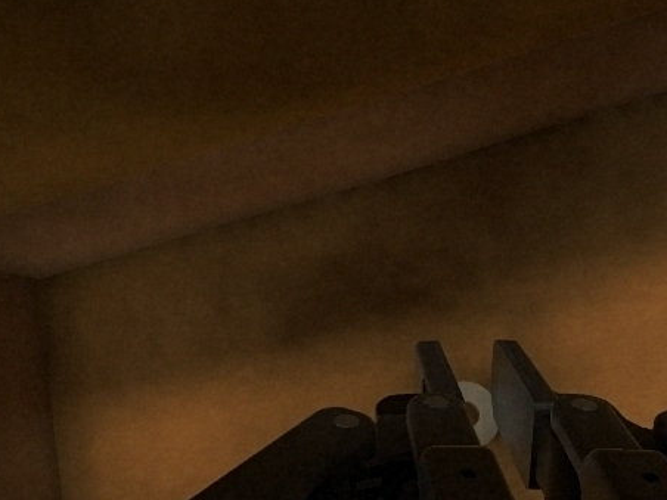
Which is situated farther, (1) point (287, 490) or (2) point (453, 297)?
(2) point (453, 297)

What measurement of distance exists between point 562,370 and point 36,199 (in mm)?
157

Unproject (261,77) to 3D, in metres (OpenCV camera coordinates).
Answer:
(-0.014, -0.033, 0.116)

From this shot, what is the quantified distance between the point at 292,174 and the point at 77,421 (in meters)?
0.117

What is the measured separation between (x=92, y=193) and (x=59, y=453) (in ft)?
0.335

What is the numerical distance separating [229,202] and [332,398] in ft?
0.240

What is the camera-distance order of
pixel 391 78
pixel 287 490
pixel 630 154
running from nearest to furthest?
pixel 287 490 → pixel 391 78 → pixel 630 154

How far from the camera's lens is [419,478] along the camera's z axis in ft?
0.333

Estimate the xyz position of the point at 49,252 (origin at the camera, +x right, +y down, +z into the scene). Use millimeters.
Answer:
(-95, 1, 202)

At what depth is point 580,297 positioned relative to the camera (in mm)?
191

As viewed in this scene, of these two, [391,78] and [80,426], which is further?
[80,426]

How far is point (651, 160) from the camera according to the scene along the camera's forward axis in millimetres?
196

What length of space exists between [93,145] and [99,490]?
0.442ft

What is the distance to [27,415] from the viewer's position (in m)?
0.202

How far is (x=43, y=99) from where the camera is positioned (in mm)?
106

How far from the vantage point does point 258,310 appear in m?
0.209

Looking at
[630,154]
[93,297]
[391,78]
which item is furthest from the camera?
[93,297]

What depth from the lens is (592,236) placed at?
0.194m

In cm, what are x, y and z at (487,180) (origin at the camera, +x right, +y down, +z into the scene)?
(5.3, -2.4, 20.4)

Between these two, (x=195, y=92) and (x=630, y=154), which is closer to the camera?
(x=195, y=92)

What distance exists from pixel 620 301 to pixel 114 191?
0.513 ft

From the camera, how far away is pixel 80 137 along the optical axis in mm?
121

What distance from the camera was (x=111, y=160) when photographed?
0.132m
